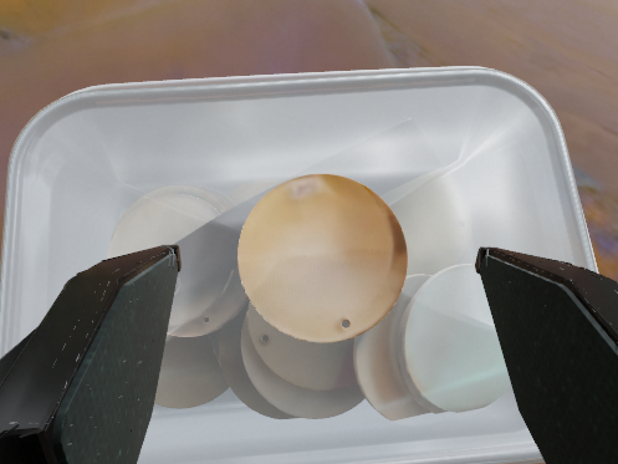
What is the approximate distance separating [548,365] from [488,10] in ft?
0.673

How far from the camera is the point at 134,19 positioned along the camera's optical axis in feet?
0.723

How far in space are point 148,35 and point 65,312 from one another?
0.189m

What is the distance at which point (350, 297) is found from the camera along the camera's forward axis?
139 mm

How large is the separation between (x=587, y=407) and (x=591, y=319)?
0.039ft

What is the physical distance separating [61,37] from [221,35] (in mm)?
71

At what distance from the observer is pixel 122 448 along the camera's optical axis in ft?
0.226

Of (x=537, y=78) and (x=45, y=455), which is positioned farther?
(x=537, y=78)

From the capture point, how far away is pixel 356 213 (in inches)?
5.72

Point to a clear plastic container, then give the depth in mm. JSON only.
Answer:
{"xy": [300, 75], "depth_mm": 161}

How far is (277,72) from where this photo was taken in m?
0.218

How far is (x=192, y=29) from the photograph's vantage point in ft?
0.724

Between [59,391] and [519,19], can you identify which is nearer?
[59,391]

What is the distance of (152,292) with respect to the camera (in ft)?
0.267

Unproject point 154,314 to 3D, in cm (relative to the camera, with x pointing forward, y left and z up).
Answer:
(8.3, 2.6, -1.4)

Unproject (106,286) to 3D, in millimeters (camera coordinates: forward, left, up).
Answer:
(68, 28, -7)

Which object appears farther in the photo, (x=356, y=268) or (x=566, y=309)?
(x=356, y=268)

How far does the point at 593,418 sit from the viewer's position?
66mm
